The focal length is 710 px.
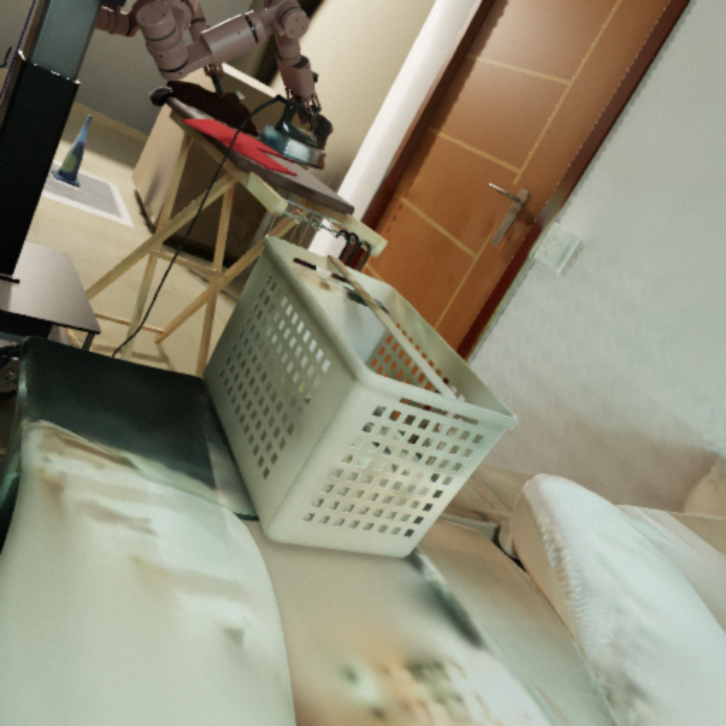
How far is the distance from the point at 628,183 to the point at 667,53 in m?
0.374

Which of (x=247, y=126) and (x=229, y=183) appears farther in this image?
(x=247, y=126)

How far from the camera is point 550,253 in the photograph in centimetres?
205.1

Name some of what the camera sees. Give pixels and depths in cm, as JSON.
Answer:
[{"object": "white soft furnishing", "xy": [614, 592], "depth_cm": 110.3}, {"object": "white laundry basket", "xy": [322, 451], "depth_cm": 89.2}]

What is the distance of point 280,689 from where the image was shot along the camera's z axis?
709 millimetres

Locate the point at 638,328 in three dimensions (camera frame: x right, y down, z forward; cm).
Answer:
(68.2, -8.6, 174.5)

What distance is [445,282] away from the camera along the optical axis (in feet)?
8.304

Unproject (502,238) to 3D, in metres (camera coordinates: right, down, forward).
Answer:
(0.461, -0.410, 2.332)

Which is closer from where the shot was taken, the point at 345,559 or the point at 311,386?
the point at 311,386

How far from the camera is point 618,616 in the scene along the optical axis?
1.078 m

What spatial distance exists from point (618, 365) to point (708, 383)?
245mm

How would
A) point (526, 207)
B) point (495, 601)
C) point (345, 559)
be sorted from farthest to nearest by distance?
point (526, 207) → point (495, 601) → point (345, 559)

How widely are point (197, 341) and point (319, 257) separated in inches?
77.21

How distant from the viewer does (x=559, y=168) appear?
2.209 m

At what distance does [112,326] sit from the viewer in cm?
279.3

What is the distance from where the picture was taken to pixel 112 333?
2.739 m

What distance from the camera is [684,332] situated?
64.51 inches

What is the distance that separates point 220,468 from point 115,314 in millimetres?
2065
